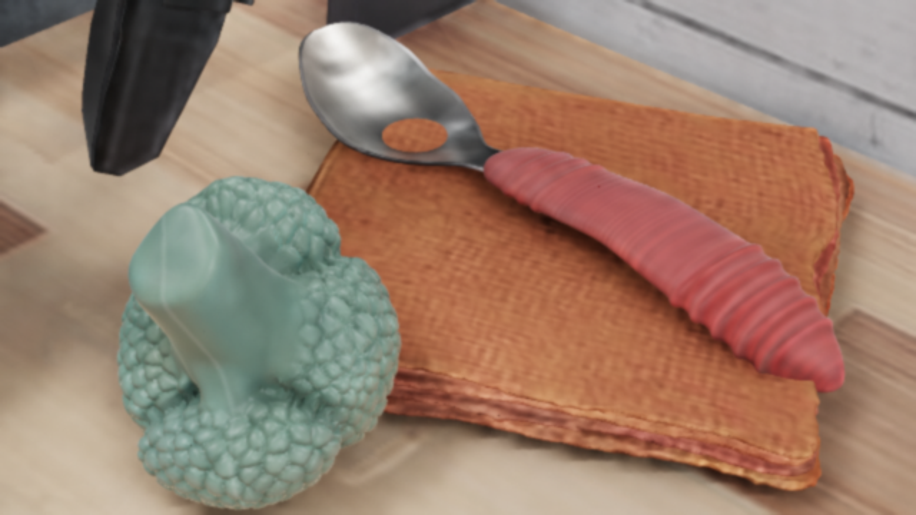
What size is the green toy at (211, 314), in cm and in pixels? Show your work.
Real size ~ 4.6 cm
Opposite edges: (141, 241), (339, 449)
Size in the image = sqrt((339 - 141)**2 + (449 - 241)**2) = 287 px
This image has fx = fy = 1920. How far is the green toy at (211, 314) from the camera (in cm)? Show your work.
Depth = focal length * real size / size in the image = 1920 * 4.6 / 287 = 30.8 cm
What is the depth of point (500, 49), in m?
0.45
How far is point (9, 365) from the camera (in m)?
0.34
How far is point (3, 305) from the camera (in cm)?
35.7
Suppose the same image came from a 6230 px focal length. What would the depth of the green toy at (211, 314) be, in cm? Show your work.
Depth = focal length * real size / size in the image = 6230 * 4.6 / 287 = 99.9 cm
